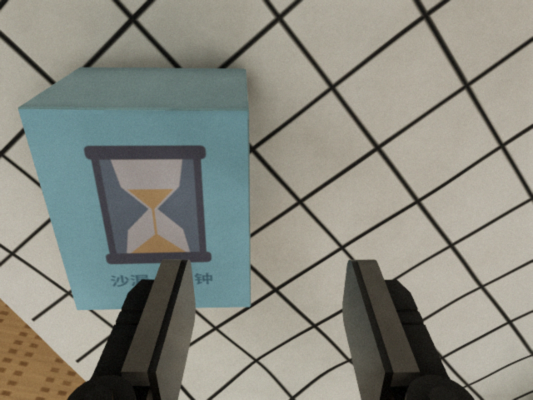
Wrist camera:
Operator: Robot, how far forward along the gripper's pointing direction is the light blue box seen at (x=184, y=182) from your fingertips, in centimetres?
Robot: Roughly 4.5 cm.
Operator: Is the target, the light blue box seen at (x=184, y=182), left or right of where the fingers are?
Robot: From what I can see, left.
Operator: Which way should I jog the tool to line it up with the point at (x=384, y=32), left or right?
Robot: I'm going with right.
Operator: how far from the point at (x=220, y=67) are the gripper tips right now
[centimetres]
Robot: My estimate: 11.3 cm.
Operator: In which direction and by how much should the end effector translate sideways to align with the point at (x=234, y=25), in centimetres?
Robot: 1.4 cm to the left.
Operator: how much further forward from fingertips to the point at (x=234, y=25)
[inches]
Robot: Approx. 4.2 in.
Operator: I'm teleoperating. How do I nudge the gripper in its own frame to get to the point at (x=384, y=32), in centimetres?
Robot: Go 4.9 cm to the right, 5.0 cm up and 10.6 cm forward.
